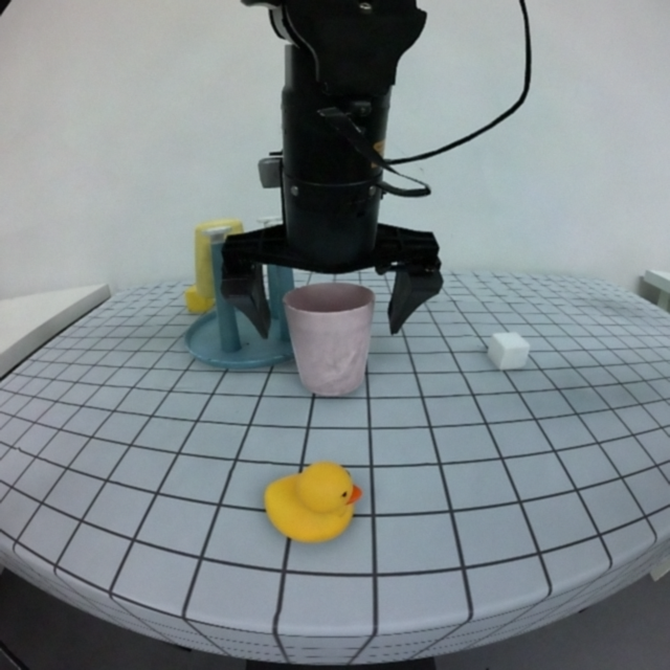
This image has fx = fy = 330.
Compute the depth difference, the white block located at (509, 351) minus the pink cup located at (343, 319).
roughly 5.8 centimeters
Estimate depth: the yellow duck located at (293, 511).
roughly 15.5 centimeters
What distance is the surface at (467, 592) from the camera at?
roughly 12.1 centimeters
